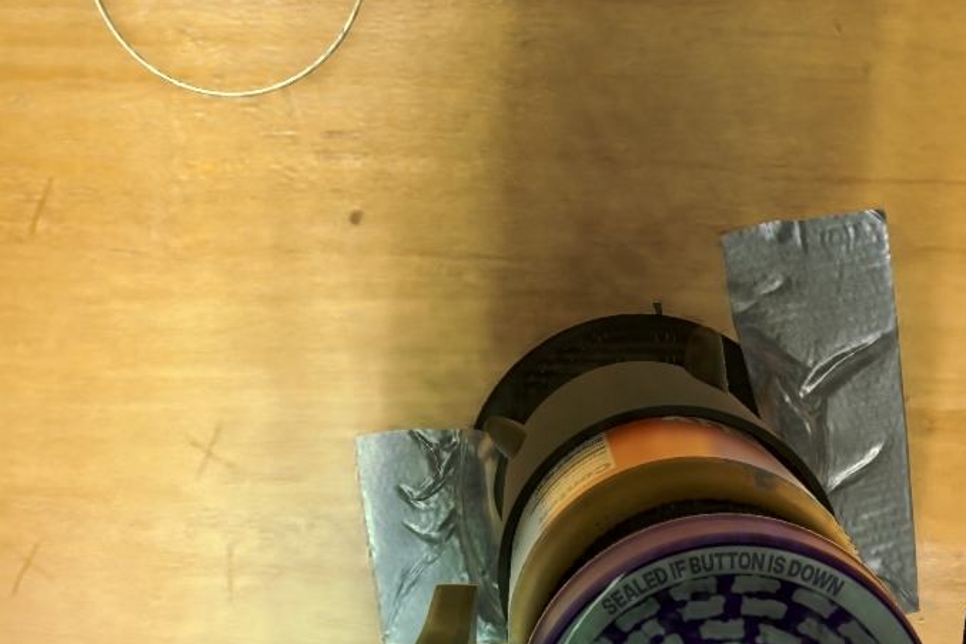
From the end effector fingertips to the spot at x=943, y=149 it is 6 inches.
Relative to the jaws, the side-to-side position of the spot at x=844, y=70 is 2 inches right.
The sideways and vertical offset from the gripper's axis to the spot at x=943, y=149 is 3 inches right and 4 inches up.
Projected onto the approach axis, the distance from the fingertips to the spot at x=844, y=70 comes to 4 inches.
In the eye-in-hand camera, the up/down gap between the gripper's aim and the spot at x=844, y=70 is 5 inches up.
